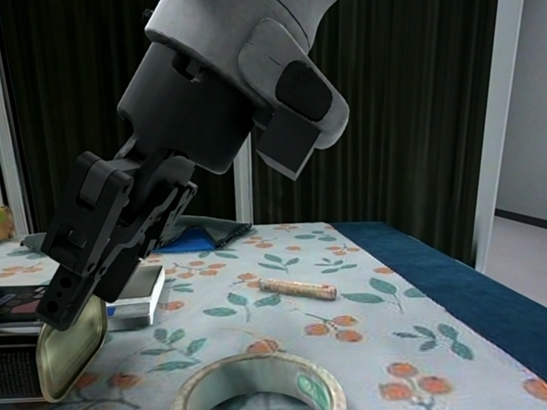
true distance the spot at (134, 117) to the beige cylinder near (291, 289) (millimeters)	249
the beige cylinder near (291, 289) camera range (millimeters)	395
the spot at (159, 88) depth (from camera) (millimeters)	206
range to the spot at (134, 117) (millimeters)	209
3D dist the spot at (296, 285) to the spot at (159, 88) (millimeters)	253
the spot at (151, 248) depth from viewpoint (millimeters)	283
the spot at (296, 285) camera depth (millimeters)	394
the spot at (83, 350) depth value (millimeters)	273
